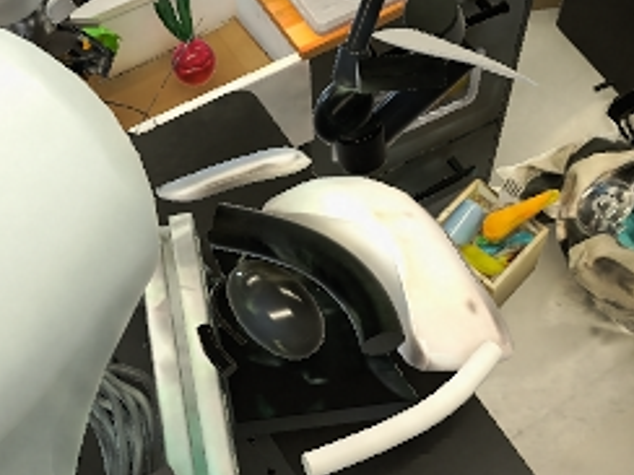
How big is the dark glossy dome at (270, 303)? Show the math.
True span ≈ 7.8 cm
Endpoints: (234, 267), (316, 350)
Span in pixels = sqrt((316 - 234)^2 + (350 - 267)^2) = 117 px
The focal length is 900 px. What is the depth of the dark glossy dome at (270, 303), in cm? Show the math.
Distance from the camera = focal length * true span / span in pixels = 900 * 7.8 / 117 = 60.0 cm
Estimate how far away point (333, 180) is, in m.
0.611
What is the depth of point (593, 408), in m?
1.358
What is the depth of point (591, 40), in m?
1.630
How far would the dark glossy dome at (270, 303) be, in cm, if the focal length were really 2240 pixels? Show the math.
Distance from the camera = focal length * true span / span in pixels = 2240 * 7.8 / 117 = 149.3 cm
